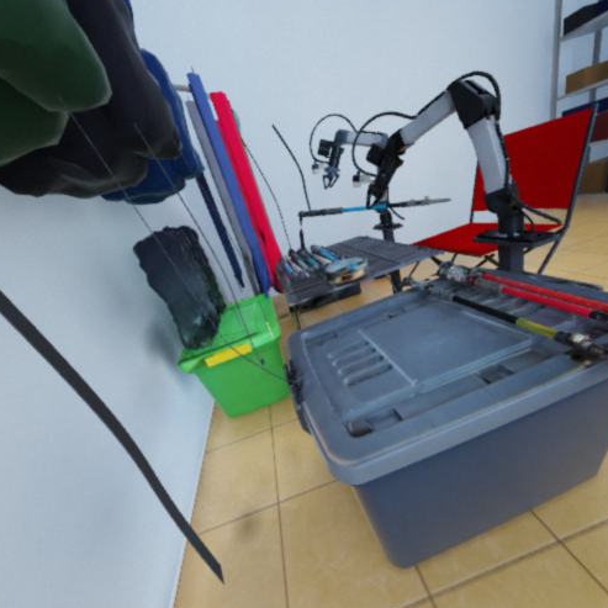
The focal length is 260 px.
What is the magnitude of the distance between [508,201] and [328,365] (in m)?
0.696

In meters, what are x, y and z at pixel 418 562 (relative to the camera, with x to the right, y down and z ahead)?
(0.252, 0.572, 0.582)

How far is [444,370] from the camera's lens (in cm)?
51.2

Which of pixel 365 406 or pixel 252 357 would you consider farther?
pixel 252 357

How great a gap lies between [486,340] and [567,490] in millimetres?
437

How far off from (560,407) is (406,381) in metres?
0.263

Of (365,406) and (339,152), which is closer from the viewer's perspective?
(365,406)

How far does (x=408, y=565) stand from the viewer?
1.888ft

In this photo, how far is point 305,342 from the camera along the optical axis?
78.5 centimetres

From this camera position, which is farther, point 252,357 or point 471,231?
point 471,231

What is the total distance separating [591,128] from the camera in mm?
990

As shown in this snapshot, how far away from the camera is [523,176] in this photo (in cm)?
126.8

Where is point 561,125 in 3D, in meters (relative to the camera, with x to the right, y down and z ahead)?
(1.051, -0.729, 1.092)

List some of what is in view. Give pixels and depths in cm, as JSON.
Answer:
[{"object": "red hiking pole", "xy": [503, 289], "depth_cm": 65.6}, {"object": "grey storage case", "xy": [474, 488], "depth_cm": 51.0}]

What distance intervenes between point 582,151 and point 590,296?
85.3 cm

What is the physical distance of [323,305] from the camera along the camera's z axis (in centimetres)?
207.9

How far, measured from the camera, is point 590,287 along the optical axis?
2.002 ft

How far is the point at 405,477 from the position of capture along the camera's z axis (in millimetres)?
442
